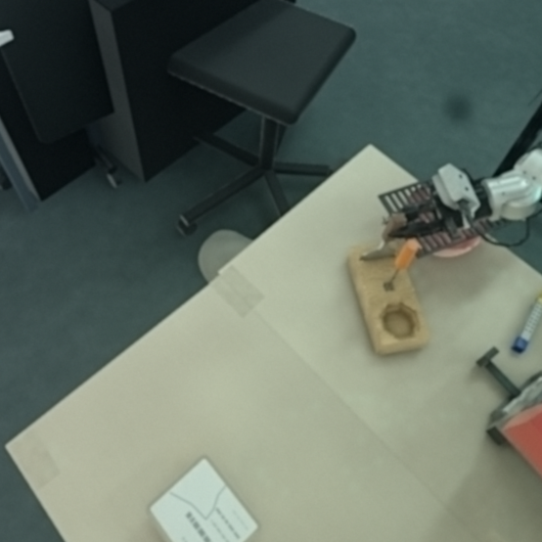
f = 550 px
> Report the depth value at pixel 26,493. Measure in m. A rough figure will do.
1.4
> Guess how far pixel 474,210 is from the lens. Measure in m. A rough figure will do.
0.8
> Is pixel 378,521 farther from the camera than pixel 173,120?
no
